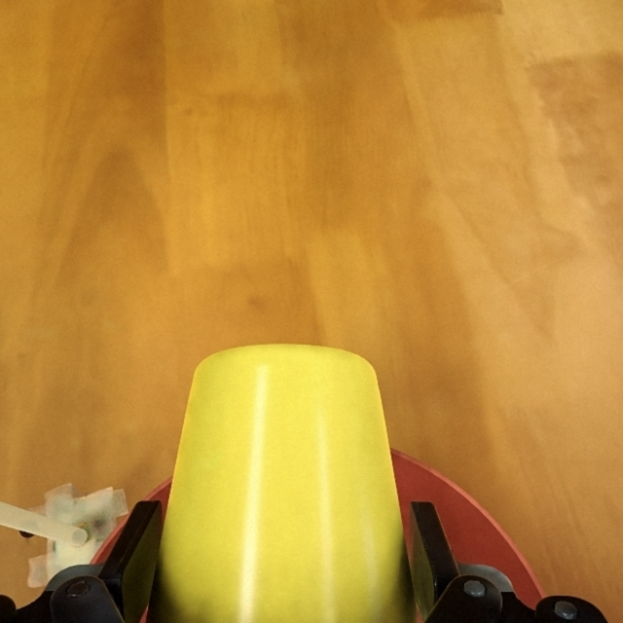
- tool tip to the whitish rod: 108 mm
